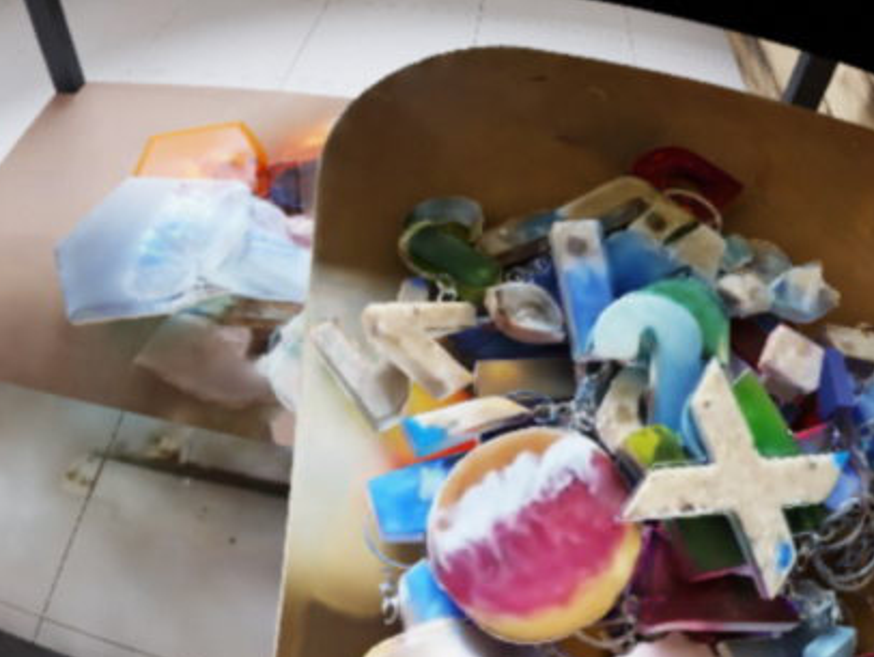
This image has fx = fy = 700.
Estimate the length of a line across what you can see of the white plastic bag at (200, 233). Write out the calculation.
Actual size ≈ 31.7 cm
Opposite edges: (56, 266), (283, 215)
Apparent size = √((283 - 56)² + (266 - 215)²) = 233 px
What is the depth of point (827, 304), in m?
0.181
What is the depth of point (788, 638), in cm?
14.3
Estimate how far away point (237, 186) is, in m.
0.974
